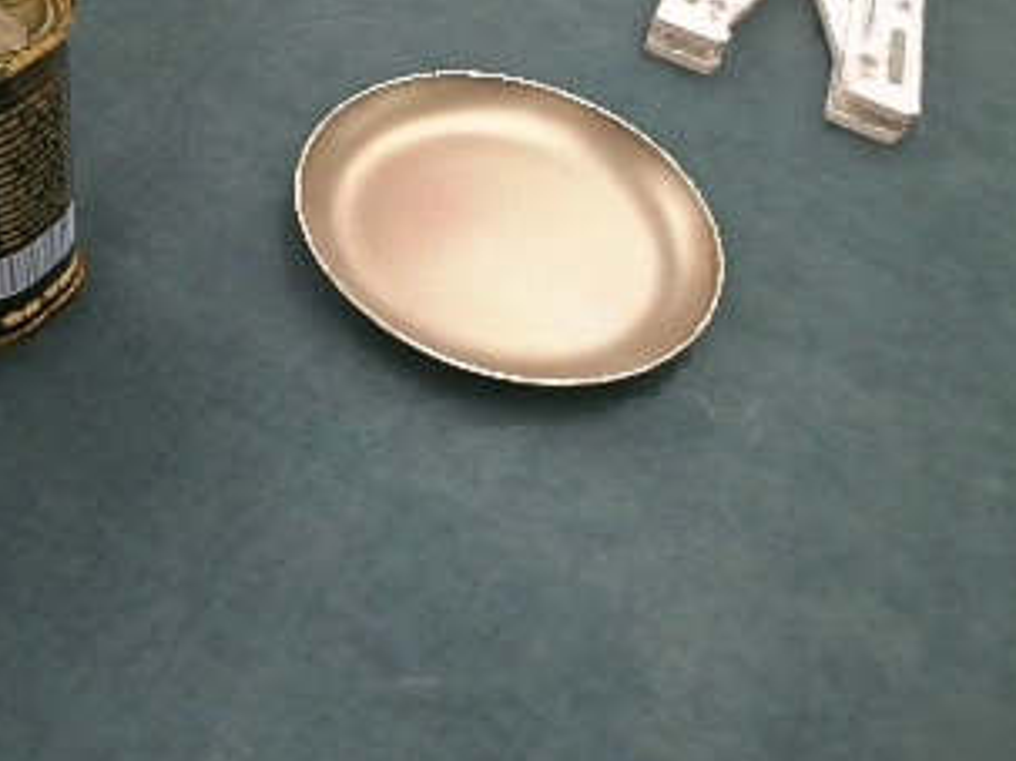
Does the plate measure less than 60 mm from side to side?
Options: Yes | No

No

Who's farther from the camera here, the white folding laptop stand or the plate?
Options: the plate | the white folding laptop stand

the white folding laptop stand

